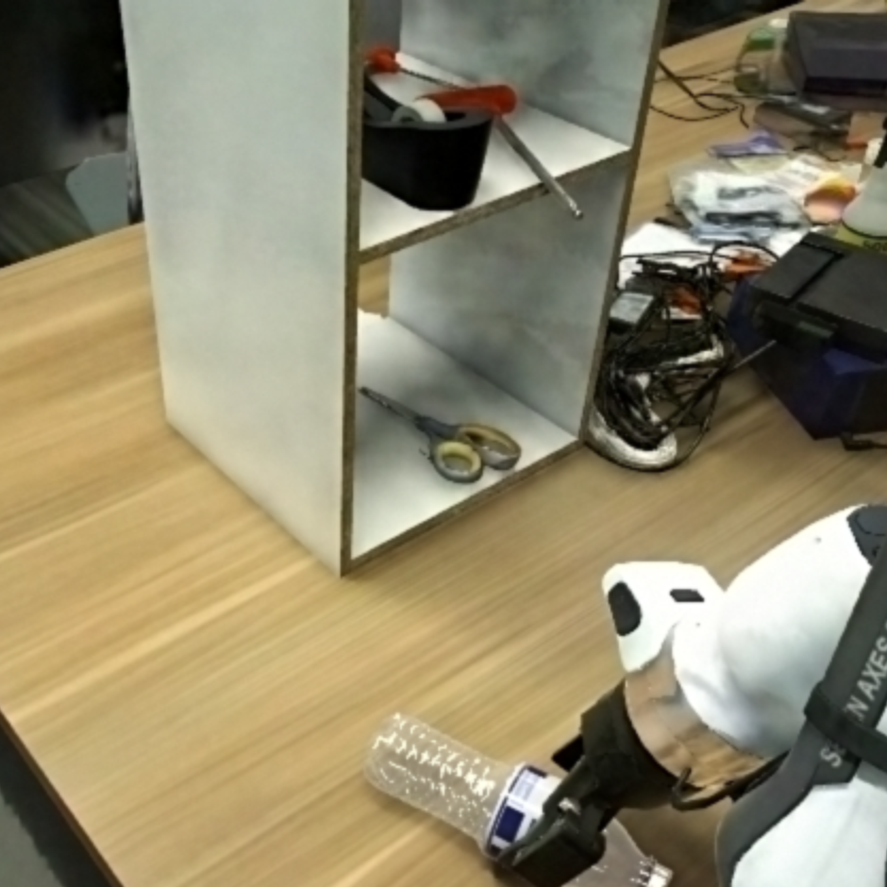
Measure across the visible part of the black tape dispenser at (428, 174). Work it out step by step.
True size ≈ 6.4 cm
Endpoints: (428, 121), (428, 210)
Apparent size = 210 - 121 = 89 px
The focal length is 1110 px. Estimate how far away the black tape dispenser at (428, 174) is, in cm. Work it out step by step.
Depth = focal length × true size / apparent size = 1110 × 6.4 / 89 = 79.8 cm
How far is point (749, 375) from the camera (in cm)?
122.0
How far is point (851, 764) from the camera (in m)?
0.417
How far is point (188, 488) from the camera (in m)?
1.075
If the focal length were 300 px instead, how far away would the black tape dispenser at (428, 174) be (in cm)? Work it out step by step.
Depth = focal length × true size / apparent size = 300 × 6.4 / 89 = 21.6 cm
